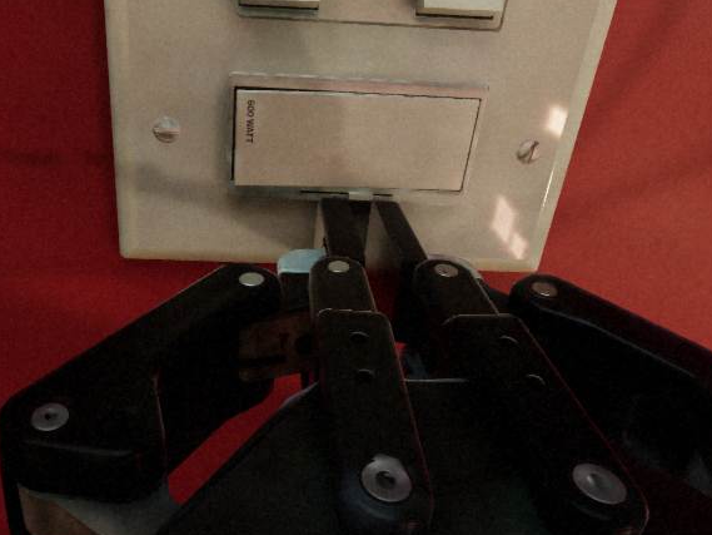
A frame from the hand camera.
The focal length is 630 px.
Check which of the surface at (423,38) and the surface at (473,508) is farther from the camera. surface at (423,38)
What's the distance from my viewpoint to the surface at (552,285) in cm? 13.2
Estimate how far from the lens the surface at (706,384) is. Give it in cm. 11.0
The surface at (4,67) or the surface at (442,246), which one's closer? surface at (4,67)
